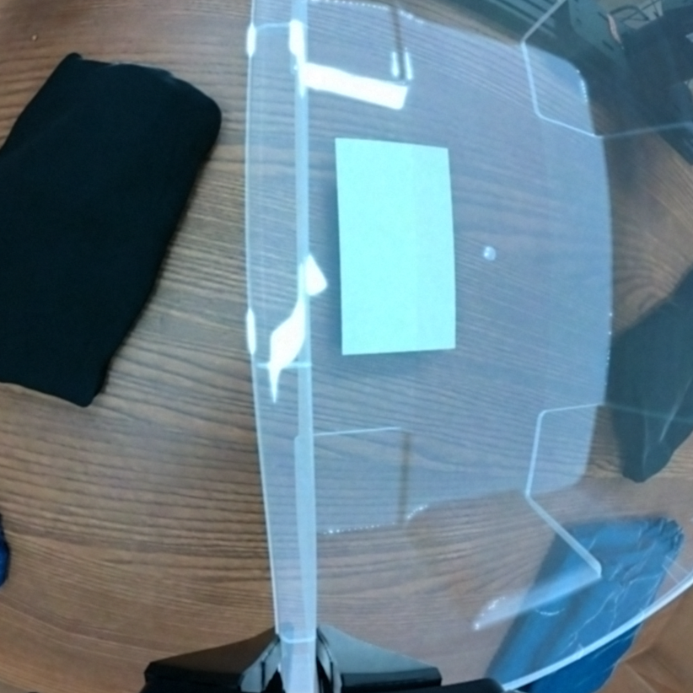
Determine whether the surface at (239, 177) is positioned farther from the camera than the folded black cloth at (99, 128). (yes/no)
Yes.
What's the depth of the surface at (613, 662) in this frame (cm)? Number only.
32.0
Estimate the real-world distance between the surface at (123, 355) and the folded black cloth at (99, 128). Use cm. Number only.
13.5
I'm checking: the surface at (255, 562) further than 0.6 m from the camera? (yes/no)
No.
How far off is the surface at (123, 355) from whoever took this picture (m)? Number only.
0.216
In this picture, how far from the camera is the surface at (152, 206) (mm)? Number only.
186
